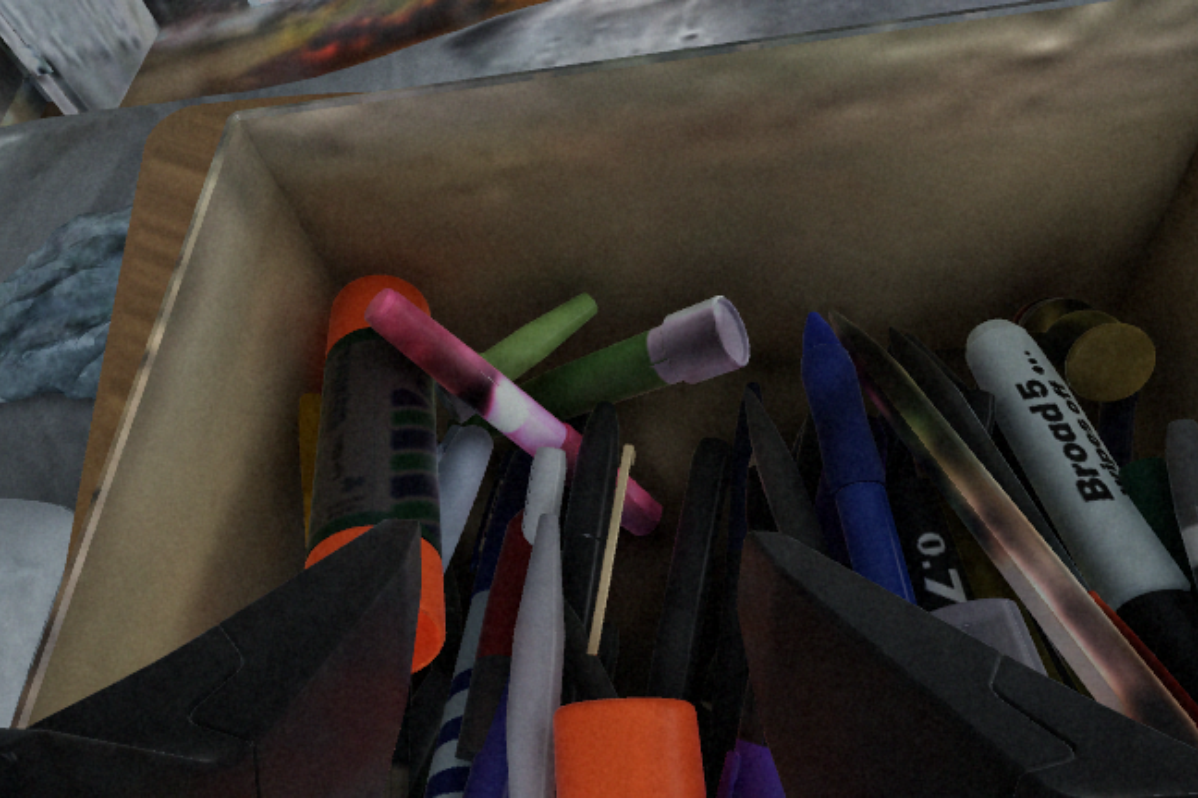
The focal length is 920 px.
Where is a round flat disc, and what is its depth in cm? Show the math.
Position in the image: (1104, 351)
Endpoints: (1015, 316), (1148, 380)
Apparent span = √((1148 - 1015)² + (380 - 316)²) = 148 px
Physical span ≈ 3.3 cm
Depth = focal length · physical span / apparent span = 920 · 3.3 / 148 = 20.5 cm
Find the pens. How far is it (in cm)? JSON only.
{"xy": [714, 350], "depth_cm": 20.0}
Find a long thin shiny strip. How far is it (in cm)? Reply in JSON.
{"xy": [1025, 562], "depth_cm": 15.2}
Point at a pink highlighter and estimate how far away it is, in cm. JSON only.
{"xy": [424, 342], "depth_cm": 19.7}
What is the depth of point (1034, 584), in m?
0.149
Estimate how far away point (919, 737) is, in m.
0.067
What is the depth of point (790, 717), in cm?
9.0
